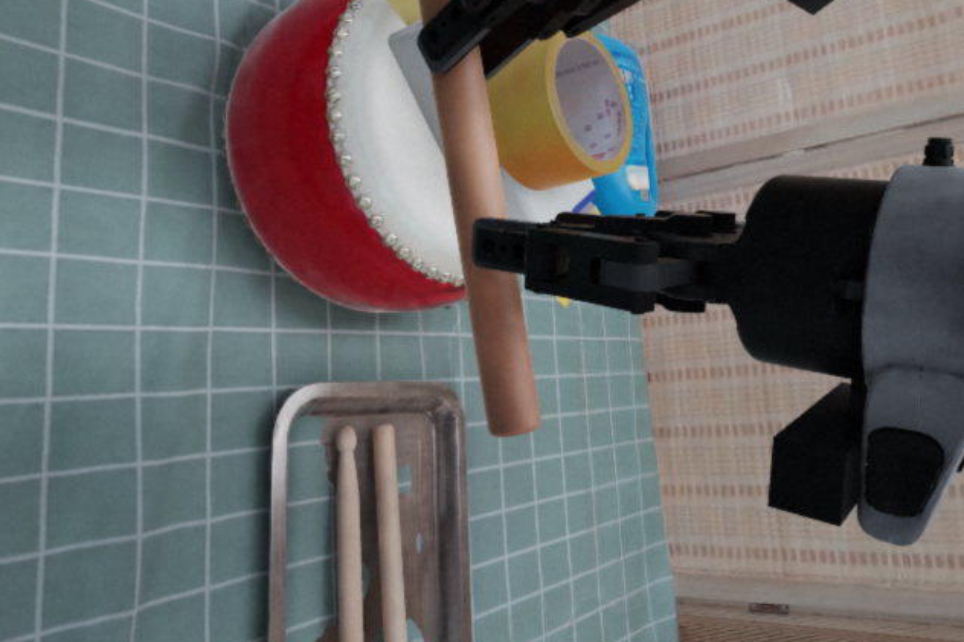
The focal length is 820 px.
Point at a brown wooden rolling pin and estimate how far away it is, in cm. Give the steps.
Pixel: (481, 290)
Opposite edges: (454, 65), (516, 435)
Span in the image = √((516 - 454)² + (435 - 65)²) = 375 px
Physical span ≈ 17.9 cm
Depth = focal length · physical span / span in the image = 820 · 17.9 / 375 = 39.1 cm
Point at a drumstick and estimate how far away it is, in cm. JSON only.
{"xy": [345, 577], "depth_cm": 55.2}
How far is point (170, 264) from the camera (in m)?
0.500
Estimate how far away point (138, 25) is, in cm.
51.1
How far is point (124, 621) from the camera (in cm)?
44.1
